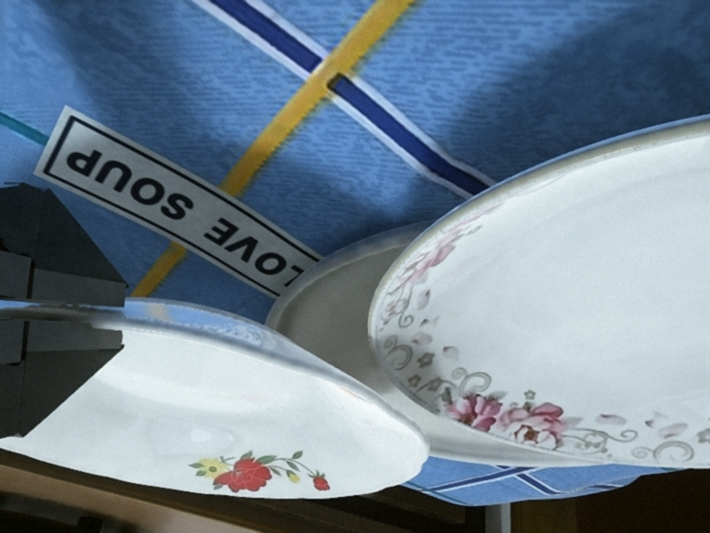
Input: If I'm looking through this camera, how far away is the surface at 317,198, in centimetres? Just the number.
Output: 19.3
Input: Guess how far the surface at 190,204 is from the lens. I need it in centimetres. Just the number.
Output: 20.6
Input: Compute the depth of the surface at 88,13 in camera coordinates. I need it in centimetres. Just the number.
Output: 15.1
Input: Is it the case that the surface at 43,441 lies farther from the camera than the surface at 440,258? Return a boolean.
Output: true
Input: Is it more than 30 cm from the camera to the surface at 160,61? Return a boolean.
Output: false
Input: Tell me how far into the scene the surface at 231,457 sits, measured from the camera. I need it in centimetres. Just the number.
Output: 28.2
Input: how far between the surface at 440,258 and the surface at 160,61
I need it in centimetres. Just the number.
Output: 8.7
